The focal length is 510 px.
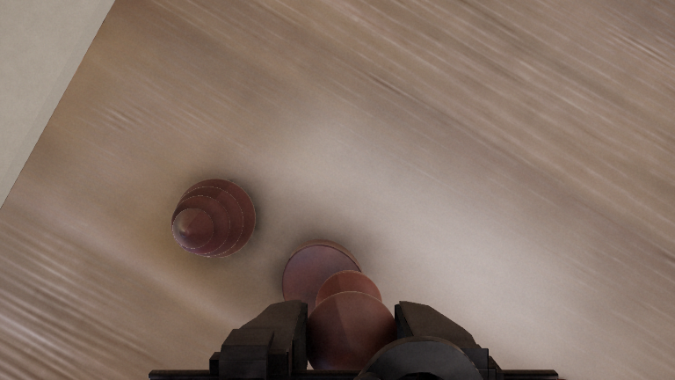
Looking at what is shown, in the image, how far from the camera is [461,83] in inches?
8.87

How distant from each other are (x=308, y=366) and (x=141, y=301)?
0.081 m

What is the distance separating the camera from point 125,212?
227 mm

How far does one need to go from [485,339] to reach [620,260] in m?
0.070

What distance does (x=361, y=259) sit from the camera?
0.229m

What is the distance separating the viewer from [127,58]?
224mm

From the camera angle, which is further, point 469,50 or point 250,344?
point 469,50

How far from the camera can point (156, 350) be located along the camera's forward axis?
23.0 cm

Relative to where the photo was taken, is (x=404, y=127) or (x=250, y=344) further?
(x=404, y=127)

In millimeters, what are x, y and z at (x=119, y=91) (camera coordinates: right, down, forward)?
(-96, -43, 225)

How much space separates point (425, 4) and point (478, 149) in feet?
0.222

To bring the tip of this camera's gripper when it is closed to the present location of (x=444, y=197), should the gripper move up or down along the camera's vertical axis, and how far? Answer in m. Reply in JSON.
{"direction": "up", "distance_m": 0.043}

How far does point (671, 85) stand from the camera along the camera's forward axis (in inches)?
8.90

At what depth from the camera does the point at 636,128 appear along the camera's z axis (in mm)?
227

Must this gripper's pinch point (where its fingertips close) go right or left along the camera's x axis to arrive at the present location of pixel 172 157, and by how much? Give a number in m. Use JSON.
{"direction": "left", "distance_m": 0.077}

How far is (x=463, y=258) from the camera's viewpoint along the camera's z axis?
0.229 meters

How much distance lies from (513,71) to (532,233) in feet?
0.237

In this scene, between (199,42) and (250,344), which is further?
(199,42)

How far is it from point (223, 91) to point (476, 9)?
0.117 metres

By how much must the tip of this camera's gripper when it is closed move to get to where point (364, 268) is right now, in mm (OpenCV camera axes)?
(8, -11, 62)

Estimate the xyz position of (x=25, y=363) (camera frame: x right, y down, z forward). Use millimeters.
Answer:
(-141, 78, 230)

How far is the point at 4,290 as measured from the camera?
229 millimetres

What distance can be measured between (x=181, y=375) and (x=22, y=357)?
0.150m

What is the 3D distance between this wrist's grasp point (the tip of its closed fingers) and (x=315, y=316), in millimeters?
22

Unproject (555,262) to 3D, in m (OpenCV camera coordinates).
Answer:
(0.098, 0.033, 0.230)
